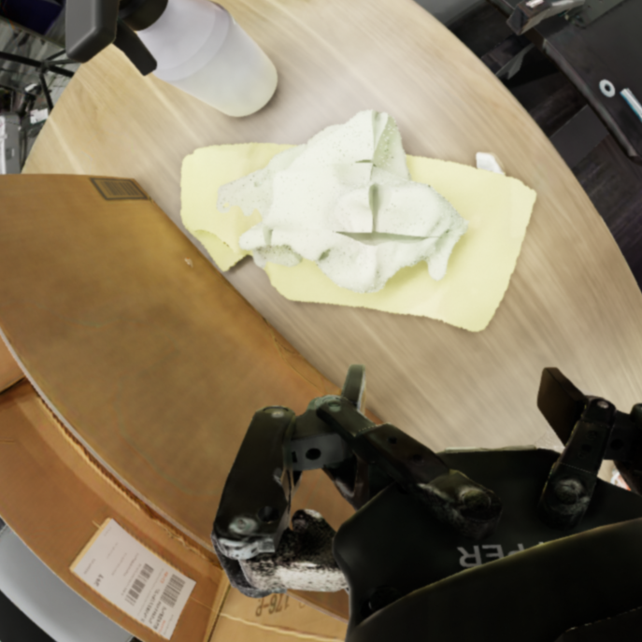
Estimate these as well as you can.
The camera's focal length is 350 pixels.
The spot at (622, 320) is it farther from camera than the crumpled pale cloth at pixel (361, 213)? True or false?
Answer:
True
Does the camera see the spot at (337, 638) at a greater distance than the spot at (396, 280)? True or false?
Answer:
False
Does the camera see the spray bottle at pixel (225, 61) from a shorter distance than the spot at (98, 582)? True or false?
Answer:
True
